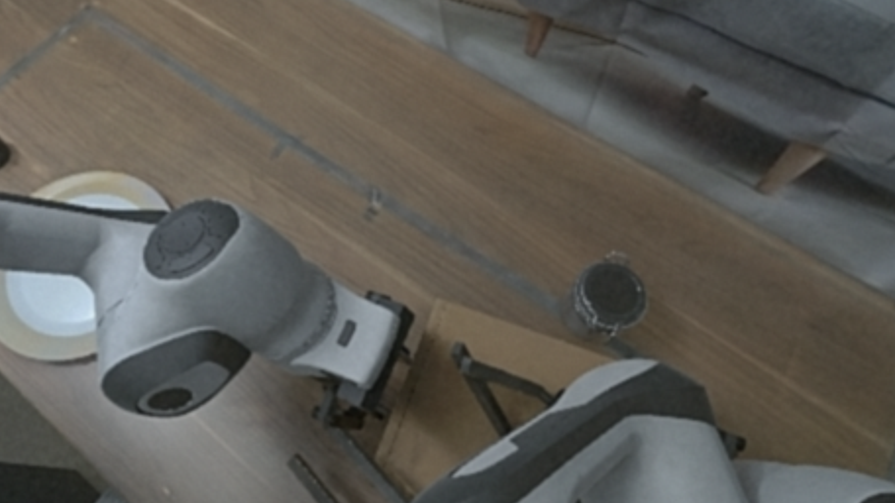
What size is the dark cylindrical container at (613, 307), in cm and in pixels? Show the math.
Real span ≈ 10.5 cm
Edges: (565, 322), (639, 280)
Apparent span = √((639 - 565)² + (322 - 280)²) = 85 px
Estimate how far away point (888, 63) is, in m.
0.566
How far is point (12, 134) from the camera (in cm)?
92.3
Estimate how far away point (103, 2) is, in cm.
104.3
